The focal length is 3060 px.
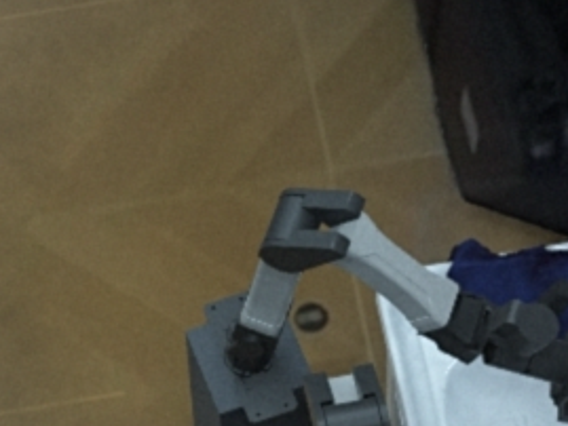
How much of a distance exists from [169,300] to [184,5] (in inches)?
24.22

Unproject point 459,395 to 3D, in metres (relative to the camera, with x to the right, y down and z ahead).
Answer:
(0.243, 0.254, 4.257)

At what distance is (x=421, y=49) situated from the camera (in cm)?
543.1

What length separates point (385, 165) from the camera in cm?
530.2

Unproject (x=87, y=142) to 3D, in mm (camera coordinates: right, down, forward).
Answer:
(-342, -123, 5341)

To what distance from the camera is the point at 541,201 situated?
5171 millimetres

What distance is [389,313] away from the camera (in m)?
4.263

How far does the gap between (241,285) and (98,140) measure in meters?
0.392

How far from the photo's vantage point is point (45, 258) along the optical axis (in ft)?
17.110

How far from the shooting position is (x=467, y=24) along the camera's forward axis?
5381mm

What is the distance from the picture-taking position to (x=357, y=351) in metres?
5.106

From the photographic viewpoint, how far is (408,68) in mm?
5410

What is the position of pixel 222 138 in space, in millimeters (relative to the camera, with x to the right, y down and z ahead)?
(-107, -131, 5339)

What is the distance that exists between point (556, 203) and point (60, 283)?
84.8 cm

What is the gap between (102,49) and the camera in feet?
17.867
